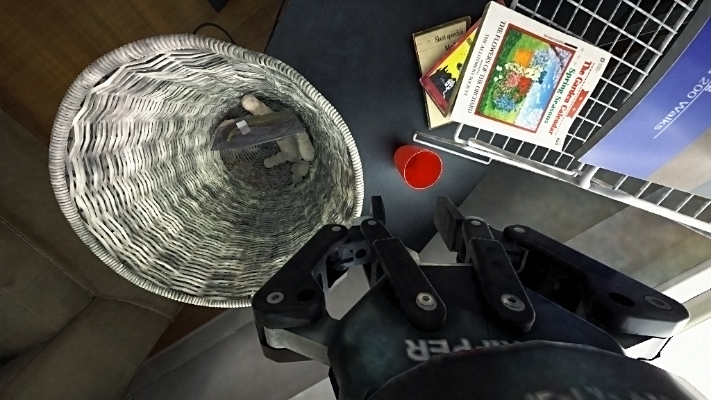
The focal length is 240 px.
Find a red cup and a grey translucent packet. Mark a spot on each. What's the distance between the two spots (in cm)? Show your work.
Red cup: at (416, 159), depth ≈ 54.8 cm
Grey translucent packet: at (245, 131), depth ≈ 40.7 cm
Gap in the image plane ≈ 32.3 cm
Depth gap = 54.8 - 40.7 = 14.1 cm
Total distance = sqrt(gap in the image plane^2 + depth gap^2) = sqrt(32.3^2 + 14.1^2) = 35.2 cm
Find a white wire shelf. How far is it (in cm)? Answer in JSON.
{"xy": [665, 212], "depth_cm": 18.1}
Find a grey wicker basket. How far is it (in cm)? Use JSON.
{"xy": [198, 71], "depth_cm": 23.3}
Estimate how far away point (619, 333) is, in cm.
7.6
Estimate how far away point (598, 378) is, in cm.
3.4
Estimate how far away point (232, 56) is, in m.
0.19
